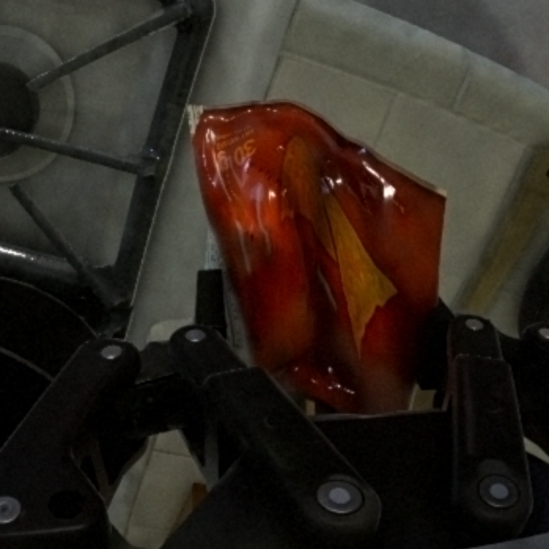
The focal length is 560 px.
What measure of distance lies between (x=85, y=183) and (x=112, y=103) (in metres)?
0.063

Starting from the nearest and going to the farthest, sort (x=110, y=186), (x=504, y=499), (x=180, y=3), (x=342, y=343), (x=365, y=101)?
(x=504, y=499) → (x=342, y=343) → (x=180, y=3) → (x=365, y=101) → (x=110, y=186)

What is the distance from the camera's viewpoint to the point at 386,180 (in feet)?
0.472

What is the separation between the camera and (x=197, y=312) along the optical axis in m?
0.138

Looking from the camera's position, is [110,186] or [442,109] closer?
[442,109]

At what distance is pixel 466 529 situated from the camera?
0.072 meters

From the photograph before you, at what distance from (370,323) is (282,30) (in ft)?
0.802

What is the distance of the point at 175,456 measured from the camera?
0.460 metres

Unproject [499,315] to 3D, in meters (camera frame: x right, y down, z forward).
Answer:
(0.186, 0.033, 0.436)

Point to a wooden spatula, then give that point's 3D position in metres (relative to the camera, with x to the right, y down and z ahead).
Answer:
(512,243), at (0.179, -0.024, 0.394)

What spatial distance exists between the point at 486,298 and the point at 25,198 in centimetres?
33.9

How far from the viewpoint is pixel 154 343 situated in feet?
0.419

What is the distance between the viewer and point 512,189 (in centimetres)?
38.6

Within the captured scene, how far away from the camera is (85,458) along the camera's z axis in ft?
0.316

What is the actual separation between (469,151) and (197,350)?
31.3cm

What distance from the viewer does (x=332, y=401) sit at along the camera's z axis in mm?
148

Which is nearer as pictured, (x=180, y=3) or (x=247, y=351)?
(x=247, y=351)

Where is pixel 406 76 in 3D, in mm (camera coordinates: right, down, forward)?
(87, -128, 340)
